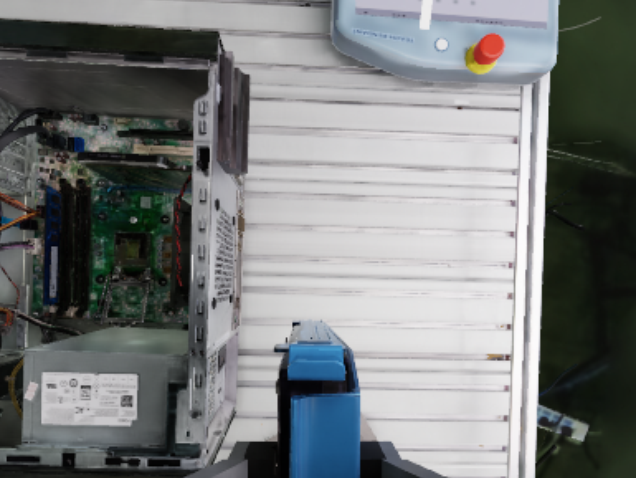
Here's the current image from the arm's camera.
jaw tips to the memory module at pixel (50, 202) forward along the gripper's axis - 285mm.
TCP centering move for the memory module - Left by 292mm / up by 160mm.
